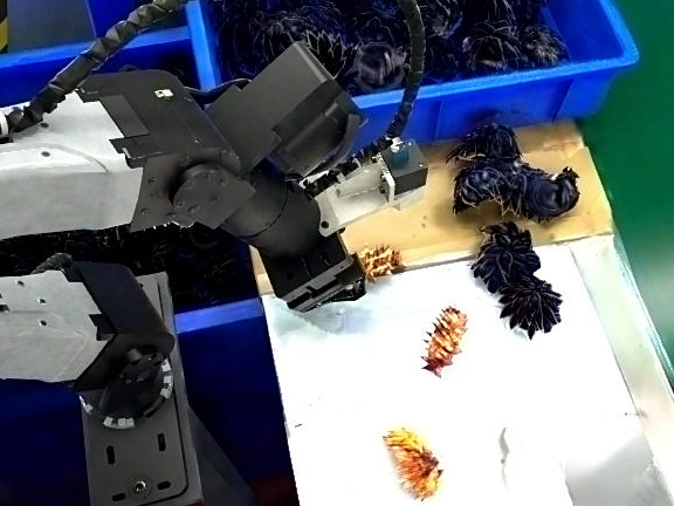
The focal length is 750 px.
* **depth diff point (25, 404) - the black spiky ball near (437, 11):** 209 mm
* **point (439, 384) ↔ the black spiky ball near (437, 11) distance:** 353 mm
* **point (369, 84) range from camera:** 760 mm
* **farther of point (399, 257) and point (221, 79):** Point (221, 79)
* **3D distance between point (357, 417) and point (221, 79):** 397 mm
* **3D dist point (25, 404) to point (488, 146):** 618 mm
* **Euclidean point (399, 257)–point (369, 84):** 179 mm
* **point (439, 384) depth:** 668 mm
